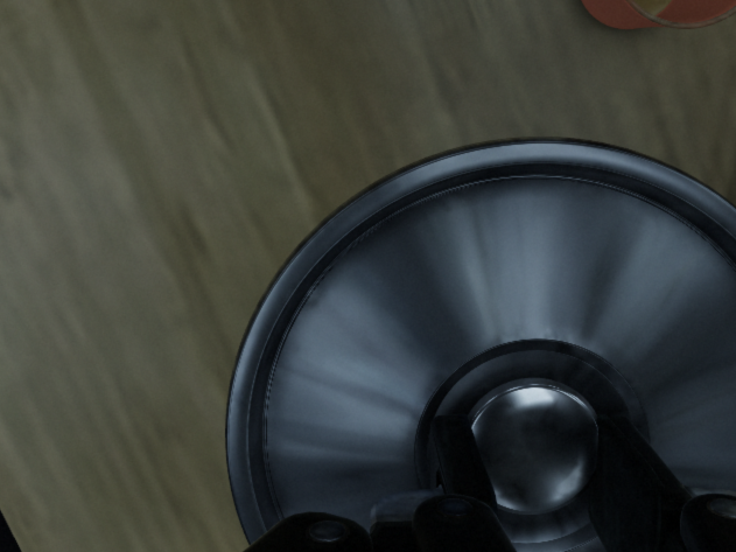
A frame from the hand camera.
[request] Quick one: depth of the spot at 205,496?
[reply] The spot at 205,496 sits about 11.5 in away.
[request] I'd like the distance from the camera to the spot at 623,274.
[reply] It's roughly 6.4 in from the lens.
[request] farther from camera: the spot at 60,169 or the spot at 507,218?
[reply] The spot at 60,169 is further.
[request] The spot at 77,239 nearer to the lens than the spot at 649,480?
[reply] No
[request] What distance separates the spot at 77,239 from the spot at 649,480?
[reply] They're about 8.0 in apart.
[request] Find the distance between the spot at 288,168 and the camera.
[reply] Estimated at 10.7 in.
[request] distance from the spot at 623,274 to the spot at 507,218?
[reply] Best guess: 1.0 in.
